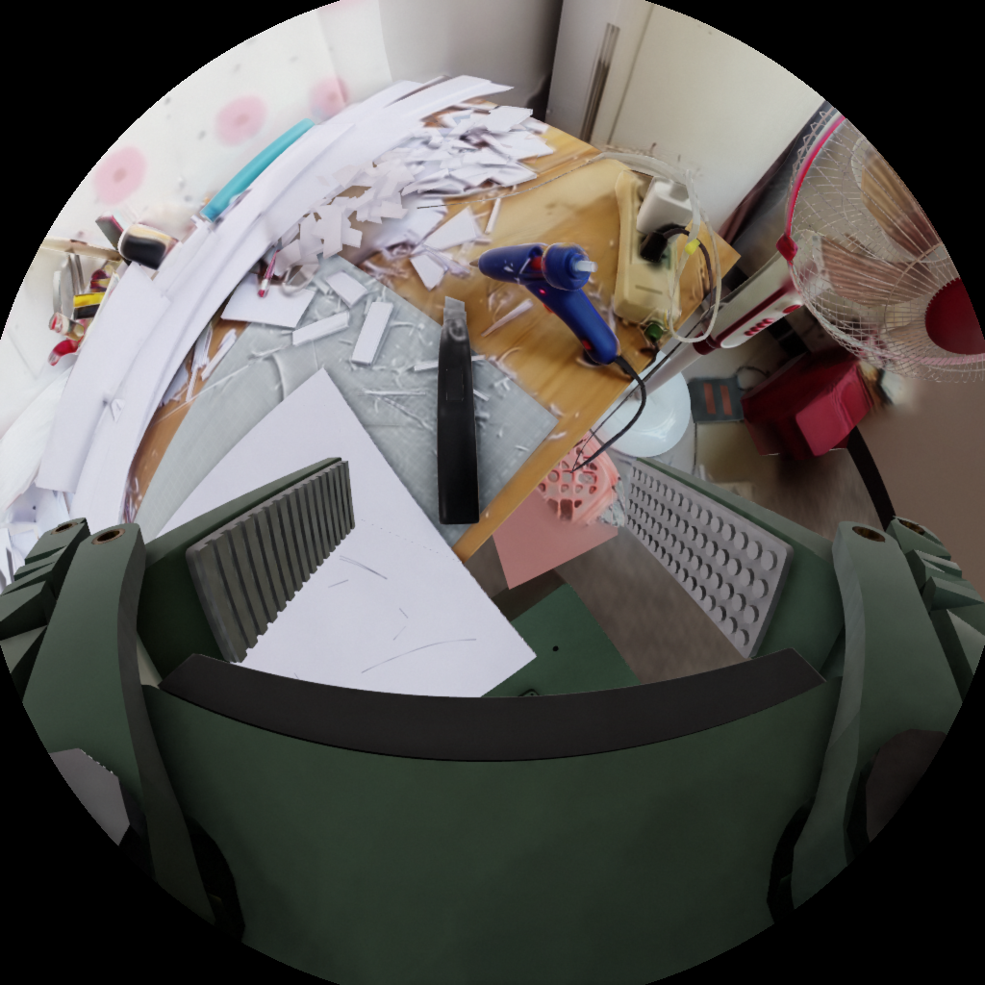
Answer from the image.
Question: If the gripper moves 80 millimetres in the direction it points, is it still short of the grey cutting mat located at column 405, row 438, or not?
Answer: yes

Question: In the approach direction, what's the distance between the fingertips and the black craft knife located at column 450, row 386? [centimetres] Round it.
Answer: 14

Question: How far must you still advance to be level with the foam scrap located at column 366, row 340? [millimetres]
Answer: 171

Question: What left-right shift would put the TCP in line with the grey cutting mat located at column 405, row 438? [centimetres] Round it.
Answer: left by 6

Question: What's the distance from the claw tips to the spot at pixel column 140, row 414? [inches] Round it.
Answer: 16

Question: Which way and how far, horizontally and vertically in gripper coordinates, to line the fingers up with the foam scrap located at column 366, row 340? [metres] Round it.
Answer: left by 0.10; up by 0.08

